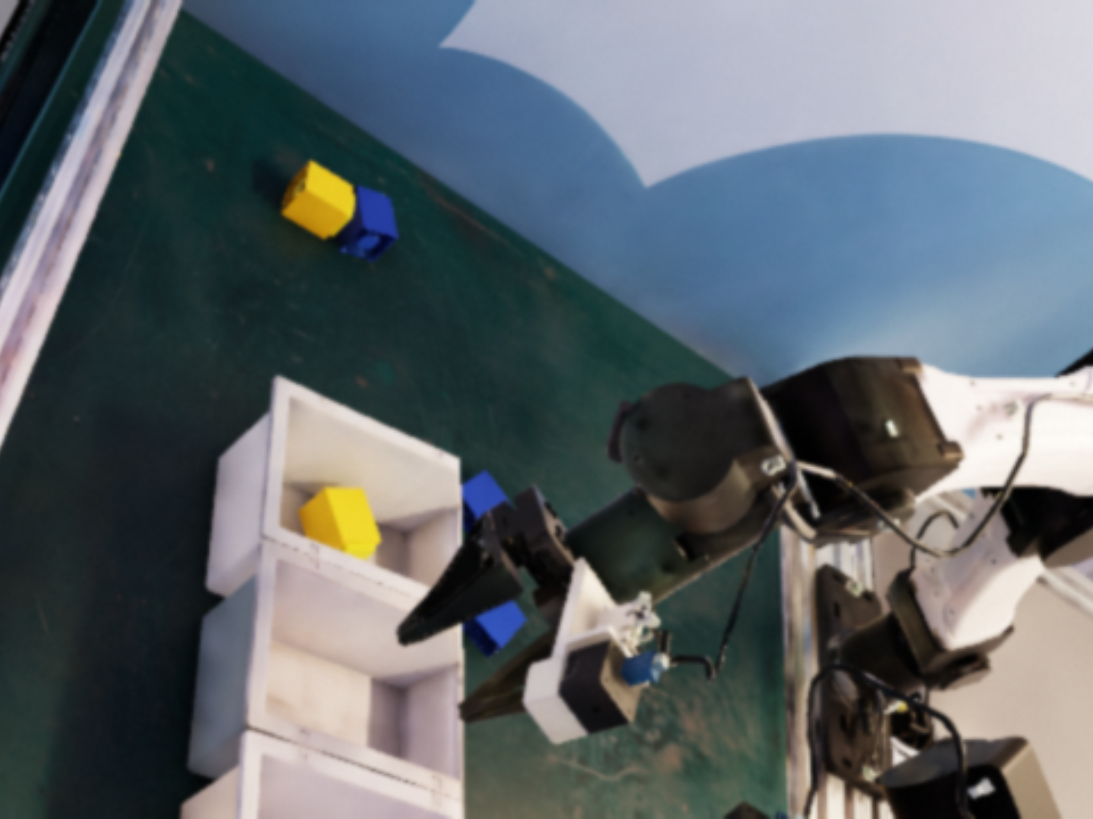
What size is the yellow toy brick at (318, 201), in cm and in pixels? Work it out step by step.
True span ~ 4.4 cm
Edge pixels: (304, 227), (334, 175)
Span in pixels = sqrt((334 - 304)**2 + (227 - 175)**2) = 60 px
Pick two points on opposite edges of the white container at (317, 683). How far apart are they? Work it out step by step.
True span ~ 16.5 cm
Edge pixels: (200, 652), (461, 694)
Span in pixels = sqrt((461 - 200)**2 + (694 - 652)**2) = 264 px
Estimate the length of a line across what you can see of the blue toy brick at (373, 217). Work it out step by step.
True span ~ 5.0 cm
Edge pixels: (360, 256), (382, 193)
Span in pixels = sqrt((382 - 360)**2 + (256 - 193)**2) = 67 px
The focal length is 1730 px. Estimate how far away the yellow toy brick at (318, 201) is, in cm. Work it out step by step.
Depth = focal length * true span / span in pixels = 1730 * 4.4 / 60 = 126.9 cm
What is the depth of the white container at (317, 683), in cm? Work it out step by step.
Depth = focal length * true span / span in pixels = 1730 * 16.5 / 264 = 108.1 cm
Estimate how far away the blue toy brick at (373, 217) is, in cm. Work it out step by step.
Depth = focal length * true span / span in pixels = 1730 * 5.0 / 67 = 129.1 cm
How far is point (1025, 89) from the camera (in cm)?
134.6
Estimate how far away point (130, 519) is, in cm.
103.2
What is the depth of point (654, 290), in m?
1.548
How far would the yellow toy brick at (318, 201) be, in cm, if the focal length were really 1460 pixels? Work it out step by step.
Depth = focal length * true span / span in pixels = 1460 * 4.4 / 60 = 107.1 cm
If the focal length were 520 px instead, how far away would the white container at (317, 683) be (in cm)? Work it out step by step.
Depth = focal length * true span / span in pixels = 520 * 16.5 / 264 = 32.5 cm
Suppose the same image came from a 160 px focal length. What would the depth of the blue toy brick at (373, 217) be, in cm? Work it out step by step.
Depth = focal length * true span / span in pixels = 160 * 5.0 / 67 = 11.9 cm
